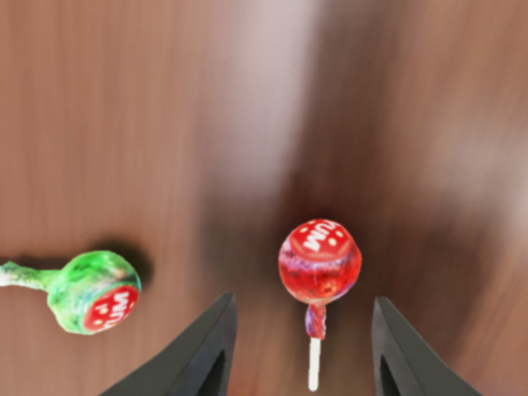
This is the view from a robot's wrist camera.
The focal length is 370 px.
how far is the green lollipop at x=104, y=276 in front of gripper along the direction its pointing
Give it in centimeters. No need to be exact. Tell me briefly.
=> 1 centimetre more.
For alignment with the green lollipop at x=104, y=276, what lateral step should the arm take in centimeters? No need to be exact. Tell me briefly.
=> 6 centimetres left.
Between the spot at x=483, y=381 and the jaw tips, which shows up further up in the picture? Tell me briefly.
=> In the picture, the jaw tips appear further up.
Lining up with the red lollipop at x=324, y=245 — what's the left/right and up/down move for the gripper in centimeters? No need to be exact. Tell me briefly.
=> 1 centimetre right and 2 centimetres up, then it's aligned.
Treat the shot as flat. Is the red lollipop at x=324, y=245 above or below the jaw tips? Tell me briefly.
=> The red lollipop at x=324, y=245 appears above the jaw tips in the shot.
